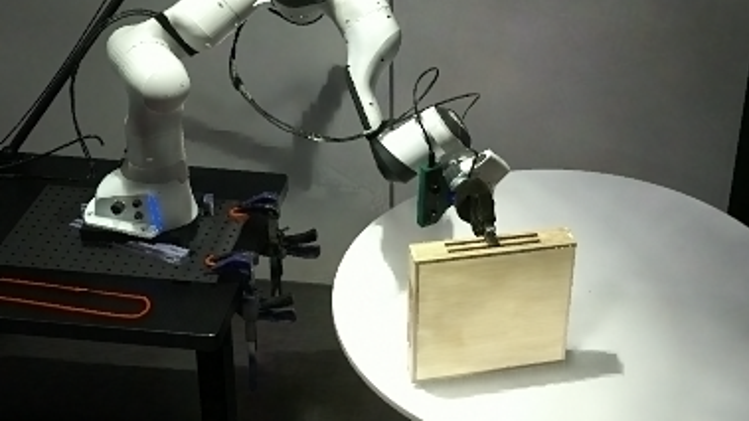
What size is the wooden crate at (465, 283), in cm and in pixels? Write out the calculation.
True size ≈ 30.8 cm
Edge pixels: (407, 314), (570, 296)
Size in pixels = √((570 - 407)² + (314 - 296)²) = 164 px
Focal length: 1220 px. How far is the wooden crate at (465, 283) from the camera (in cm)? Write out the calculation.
Distance = focal length × true size / size in pixels = 1220 × 30.8 / 164 = 229.1 cm
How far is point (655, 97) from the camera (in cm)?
339.4
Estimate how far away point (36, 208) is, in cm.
258.8
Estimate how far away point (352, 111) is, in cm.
347.2
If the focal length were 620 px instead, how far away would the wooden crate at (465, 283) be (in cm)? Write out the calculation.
Distance = focal length × true size / size in pixels = 620 × 30.8 / 164 = 116.4 cm
